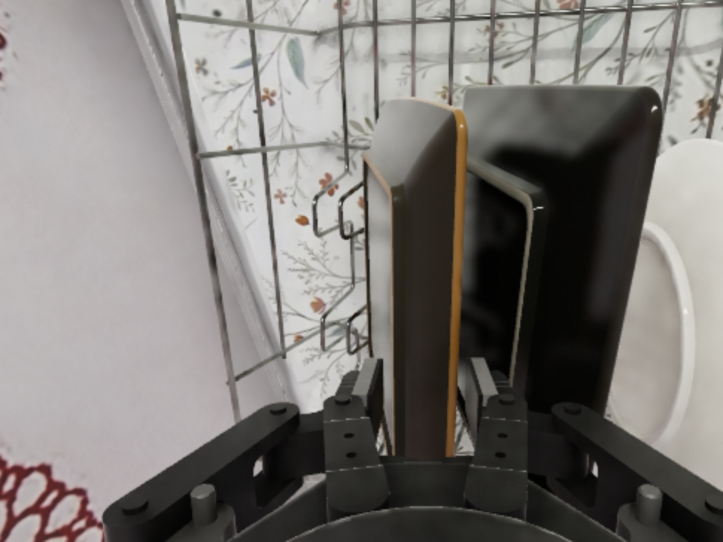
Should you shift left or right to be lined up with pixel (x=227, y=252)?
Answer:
My answer: left.
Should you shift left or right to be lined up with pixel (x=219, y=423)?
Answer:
My answer: left.
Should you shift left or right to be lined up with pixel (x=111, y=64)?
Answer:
My answer: left.
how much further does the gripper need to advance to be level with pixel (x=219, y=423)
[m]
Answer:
0.247 meters ahead.
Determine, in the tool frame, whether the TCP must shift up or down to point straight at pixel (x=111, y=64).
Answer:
It's up in the gripper's frame.
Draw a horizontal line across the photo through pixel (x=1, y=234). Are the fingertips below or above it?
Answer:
The fingertips appear below pixel (x=1, y=234) in the photo.
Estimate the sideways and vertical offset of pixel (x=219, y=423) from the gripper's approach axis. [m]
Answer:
You'd move 0.187 meters to the left and 0.144 meters down.
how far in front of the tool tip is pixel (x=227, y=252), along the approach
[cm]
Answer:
Pixel (x=227, y=252) is 27.3 centimeters ahead.
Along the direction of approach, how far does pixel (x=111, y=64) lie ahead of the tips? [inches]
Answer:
10.9 inches more.
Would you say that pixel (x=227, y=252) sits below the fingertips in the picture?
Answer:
No.
